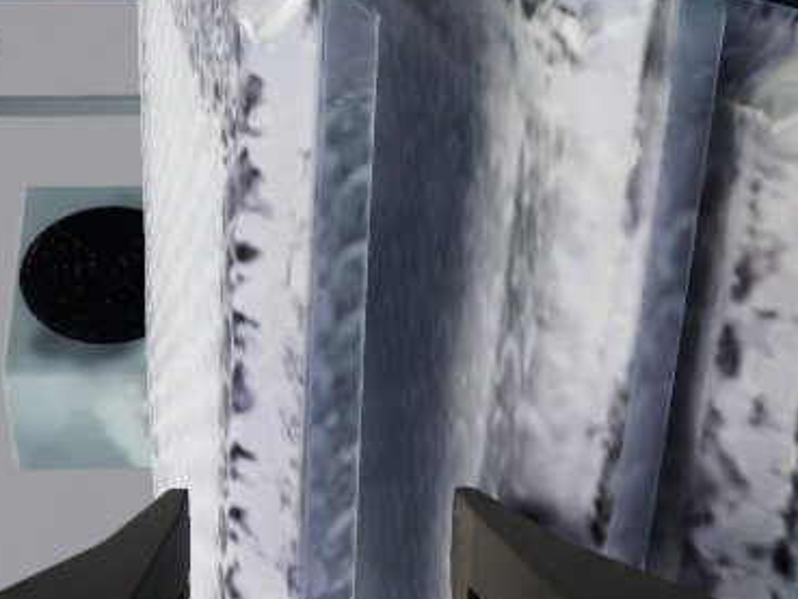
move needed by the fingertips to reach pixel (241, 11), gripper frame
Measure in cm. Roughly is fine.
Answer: left by 1, up by 6, forward by 3
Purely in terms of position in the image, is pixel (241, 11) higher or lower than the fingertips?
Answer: higher
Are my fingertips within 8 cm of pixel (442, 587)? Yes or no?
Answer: yes
